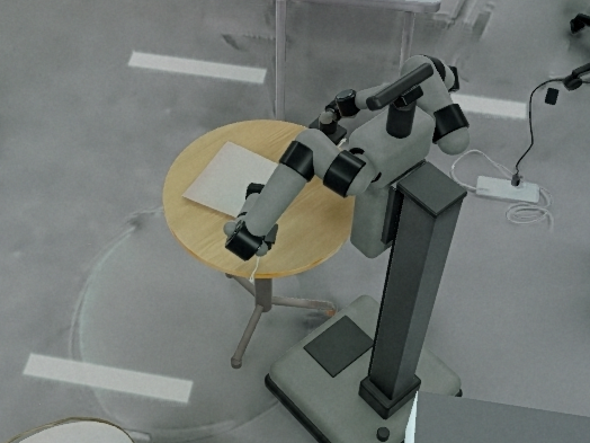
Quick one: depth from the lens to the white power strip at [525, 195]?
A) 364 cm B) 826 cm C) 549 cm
A
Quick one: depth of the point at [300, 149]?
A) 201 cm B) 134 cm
A
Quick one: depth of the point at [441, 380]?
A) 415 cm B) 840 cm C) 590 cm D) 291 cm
D
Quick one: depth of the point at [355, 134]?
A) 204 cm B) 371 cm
A
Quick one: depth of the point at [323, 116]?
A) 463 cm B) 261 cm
B
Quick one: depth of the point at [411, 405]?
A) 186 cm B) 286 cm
B
